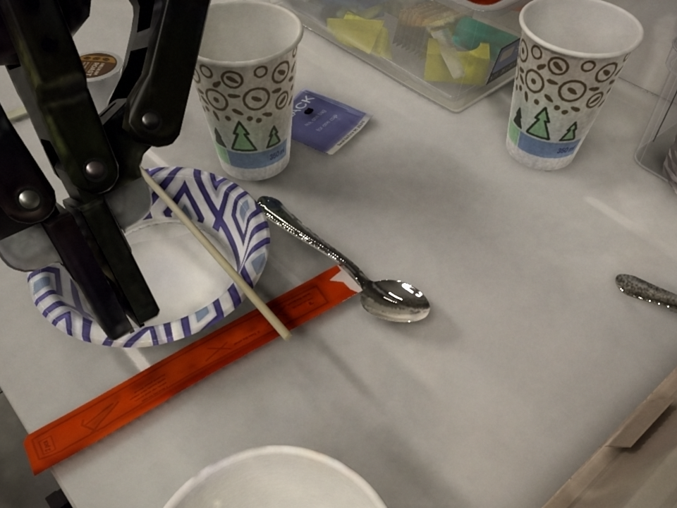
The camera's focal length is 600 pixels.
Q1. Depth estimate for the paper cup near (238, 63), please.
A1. about 39.4 centimeters

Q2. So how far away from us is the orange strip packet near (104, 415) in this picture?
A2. about 34.5 centimeters

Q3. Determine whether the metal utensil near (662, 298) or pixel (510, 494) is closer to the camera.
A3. pixel (510, 494)

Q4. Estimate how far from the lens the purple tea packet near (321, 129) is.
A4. about 53.0 centimeters

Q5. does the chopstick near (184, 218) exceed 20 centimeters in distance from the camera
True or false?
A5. true

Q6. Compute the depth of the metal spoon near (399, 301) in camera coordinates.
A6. about 40.4 centimeters

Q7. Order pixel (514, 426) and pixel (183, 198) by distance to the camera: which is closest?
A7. pixel (514, 426)

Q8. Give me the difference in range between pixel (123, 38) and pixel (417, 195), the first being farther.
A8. about 15.9 centimeters

